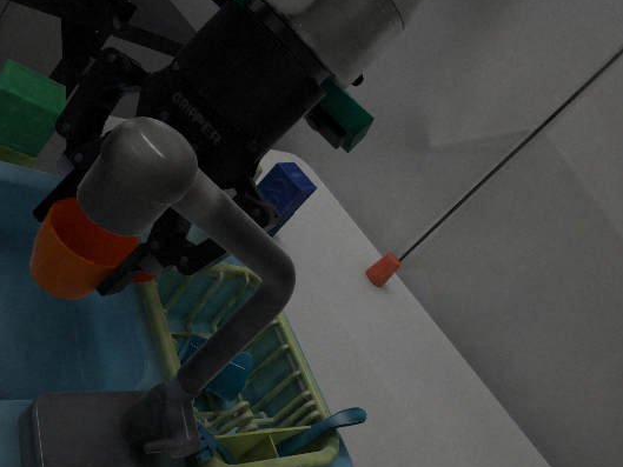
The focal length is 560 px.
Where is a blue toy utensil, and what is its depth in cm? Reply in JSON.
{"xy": [282, 451], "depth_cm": 41.0}
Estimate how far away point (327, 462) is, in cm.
40.5
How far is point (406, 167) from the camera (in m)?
1.091
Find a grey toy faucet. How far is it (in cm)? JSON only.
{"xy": [145, 447], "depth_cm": 27.3}
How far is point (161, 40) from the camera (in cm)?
81.5
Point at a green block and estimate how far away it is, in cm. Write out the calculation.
Location: (14, 98)
Edges: (3, 145), (38, 73)
Span in the image = √((38 − 3)² + (145 − 73)²) = 80 px
Actual span ≈ 7.4 cm
Depth = focal length × actual span ÷ span in the image = 560 × 7.4 ÷ 80 = 51.8 cm
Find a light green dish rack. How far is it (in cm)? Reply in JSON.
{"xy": [259, 466], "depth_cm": 35.8}
